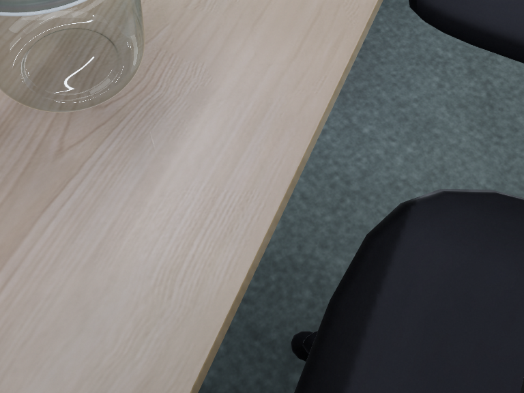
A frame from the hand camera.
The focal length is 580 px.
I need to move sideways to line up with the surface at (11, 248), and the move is 97 mm to the left.
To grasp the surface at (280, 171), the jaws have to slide right.
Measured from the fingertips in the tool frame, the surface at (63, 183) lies 82 mm to the left, 27 mm down and 153 mm forward.
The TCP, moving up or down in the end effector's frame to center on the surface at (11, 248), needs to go 44 mm down.
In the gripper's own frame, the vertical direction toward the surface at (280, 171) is down.
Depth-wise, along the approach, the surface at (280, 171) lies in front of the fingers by 160 mm.
